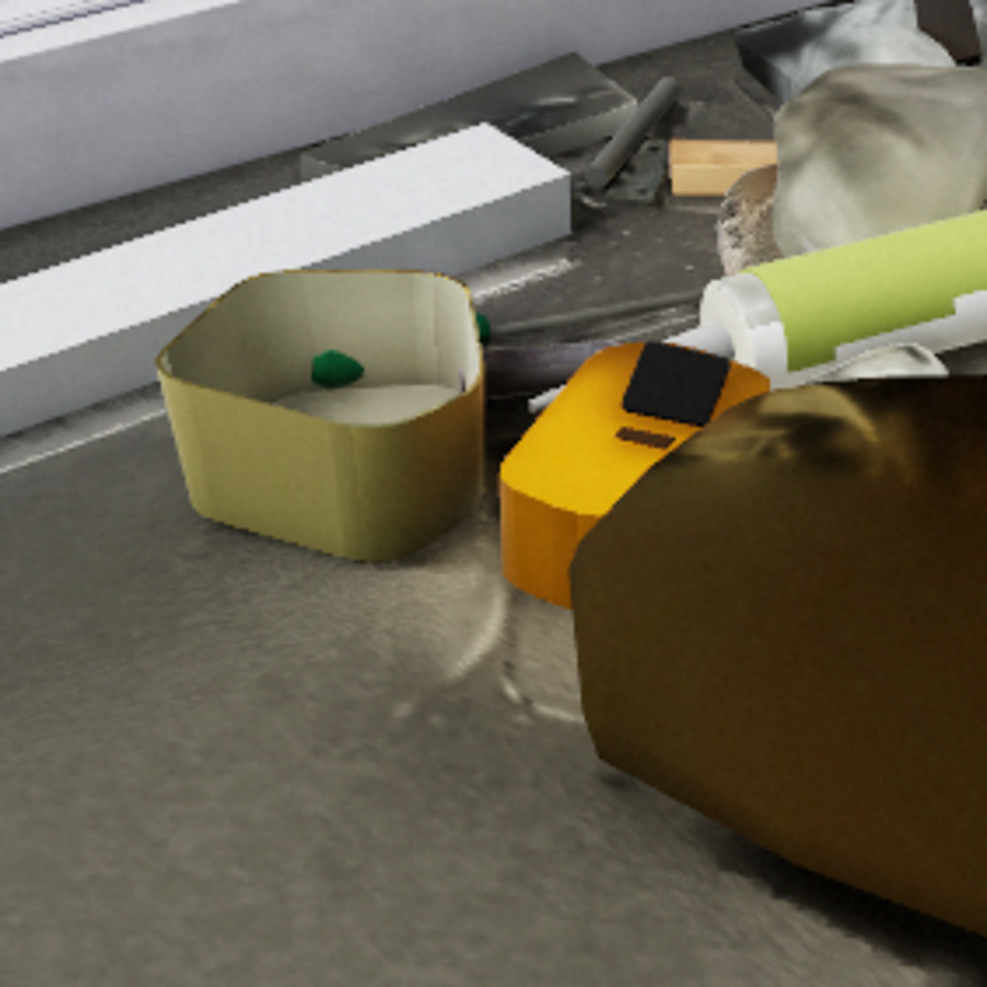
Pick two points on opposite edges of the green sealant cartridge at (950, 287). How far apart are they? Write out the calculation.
Real size: about 5.1 cm
Edges: (935, 224), (964, 345)
Size in the image = sqrt((964 - 935)^2 + (345 - 224)^2) = 124 px
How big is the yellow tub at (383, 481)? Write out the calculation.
Real size: about 11.9 cm
Edges: (168, 416), (483, 416)
Size in the image = 483 - 168 = 315 px
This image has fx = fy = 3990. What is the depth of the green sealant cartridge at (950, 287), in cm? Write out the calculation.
Distance = focal length * real size / size in the image = 3990 * 5.1 / 124 = 164.1 cm
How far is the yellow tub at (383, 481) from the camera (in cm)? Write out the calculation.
Distance = focal length * real size / size in the image = 3990 * 11.9 / 315 = 150.7 cm
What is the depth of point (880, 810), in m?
1.270
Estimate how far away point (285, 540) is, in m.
1.529
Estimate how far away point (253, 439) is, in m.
1.497
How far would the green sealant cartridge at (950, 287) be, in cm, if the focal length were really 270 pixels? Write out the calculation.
Distance = focal length * real size / size in the image = 270 * 5.1 / 124 = 11.1 cm
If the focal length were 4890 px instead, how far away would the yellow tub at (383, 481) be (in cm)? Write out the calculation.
Distance = focal length * real size / size in the image = 4890 * 11.9 / 315 = 184.7 cm
